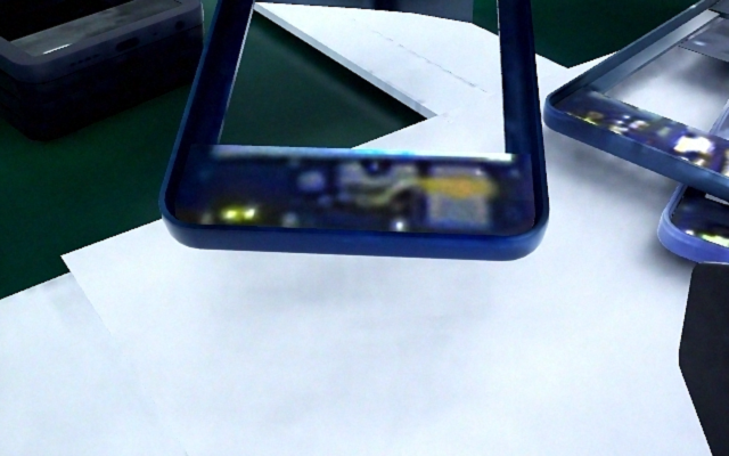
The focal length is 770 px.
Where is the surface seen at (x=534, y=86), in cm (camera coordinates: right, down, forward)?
(3.7, -3.1, 16.9)

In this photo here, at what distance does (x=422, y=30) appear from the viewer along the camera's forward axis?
329mm

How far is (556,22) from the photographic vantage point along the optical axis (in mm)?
355

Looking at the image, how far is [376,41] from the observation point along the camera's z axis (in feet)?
1.04

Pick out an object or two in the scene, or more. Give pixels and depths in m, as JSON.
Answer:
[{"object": "white strip", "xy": [334, 32], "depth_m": 0.325}]

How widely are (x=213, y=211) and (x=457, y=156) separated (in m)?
0.05

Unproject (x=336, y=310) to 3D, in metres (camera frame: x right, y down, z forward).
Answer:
(-0.007, 0.021, 0.199)

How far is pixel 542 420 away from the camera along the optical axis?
17.3cm

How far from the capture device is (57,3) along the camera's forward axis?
1.163 feet

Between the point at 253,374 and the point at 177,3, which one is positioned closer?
the point at 253,374

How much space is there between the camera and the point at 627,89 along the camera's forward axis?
28.9 cm

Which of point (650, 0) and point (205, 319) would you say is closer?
point (205, 319)

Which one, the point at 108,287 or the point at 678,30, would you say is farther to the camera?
the point at 678,30

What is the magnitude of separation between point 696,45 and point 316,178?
0.634ft

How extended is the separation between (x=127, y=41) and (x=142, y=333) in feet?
0.43

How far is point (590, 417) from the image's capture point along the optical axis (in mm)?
173

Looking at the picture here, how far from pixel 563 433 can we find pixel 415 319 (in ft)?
0.15

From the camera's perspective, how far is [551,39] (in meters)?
0.34
